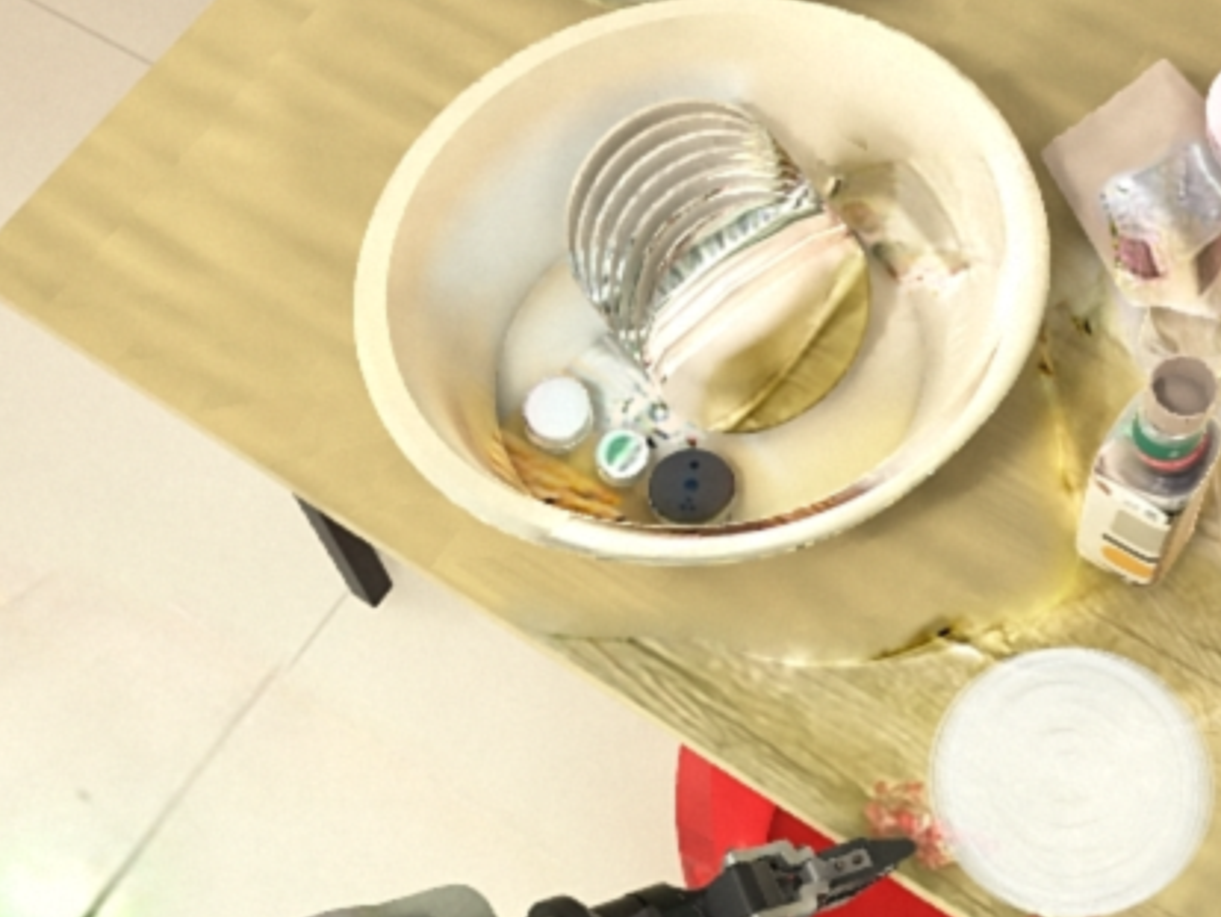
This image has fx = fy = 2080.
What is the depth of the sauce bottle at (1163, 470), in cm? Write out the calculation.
Real size ≈ 6.1 cm
Edge pixels: (1100, 448), (1206, 486)
Size in pixels = √((1206 − 1100)² + (486 − 448)²) = 113 px
Depth = focal length × real size / size in pixels = 2080 × 6.1 / 113 = 112.3 cm
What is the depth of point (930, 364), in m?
1.208
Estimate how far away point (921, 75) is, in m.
1.149
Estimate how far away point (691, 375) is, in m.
1.178
